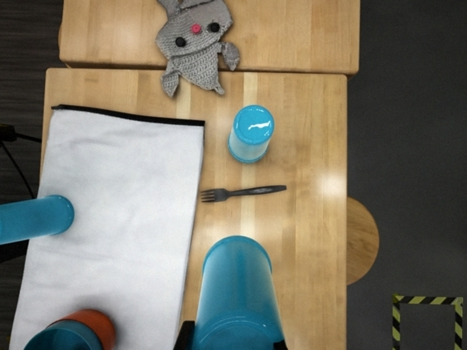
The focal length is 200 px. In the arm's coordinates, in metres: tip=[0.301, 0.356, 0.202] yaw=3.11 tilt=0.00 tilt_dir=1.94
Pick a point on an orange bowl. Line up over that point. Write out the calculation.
Orange bowl: at (105, 334)
Where the gripper would land: (232, 233)
Error right in the picture: about -0.215 m
Error up in the picture: about -0.162 m
Picture right, in the arm's axes = (cos(yaw), sin(yaw)) = (cos(3.11), sin(3.11)) = (-1.000, 0.032)
Picture up, in the arm's axes = (-sin(yaw), cos(yaw)) = (-0.032, -1.000)
Move = error right * picture right + error up * picture up = -0.215 * (-1.000, 0.032) + (-0.162) * (-0.032, -1.000) = (0.220, 0.155) m
Target = tip + move = (0.301, 0.356) + (0.220, 0.155) = (0.521, 0.511) m
Distance to move = sqrt(0.220^2 + 0.155^2) = 0.269 m
Lined up to begin with (within 0.02 m)? 0.269 >= 0.02, so no
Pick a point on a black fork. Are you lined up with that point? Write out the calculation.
Black fork: at (222, 193)
Where the gripper would land: (232, 233)
Error right in the picture: about -0.018 m
Error up in the picture: about 0.075 m
Picture right, in the arm's axes = (cos(yaw), sin(yaw)) = (cos(3.11), sin(3.11)) = (-1.000, 0.032)
Picture up, in the arm's axes = (-sin(yaw), cos(yaw)) = (-0.032, -1.000)
Move = error right * picture right + error up * picture up = -0.018 * (-1.000, 0.032) + 0.075 * (-0.032, -1.000) = (0.016, -0.076) m
Target = tip + move = (0.301, 0.356) + (0.016, -0.076) = (0.317, 0.280) m
Distance to move = sqrt(0.016^2 + (-0.076)^2) = 0.078 m
Lined up (within 0.02 m)? 0.078 >= 0.02, so no
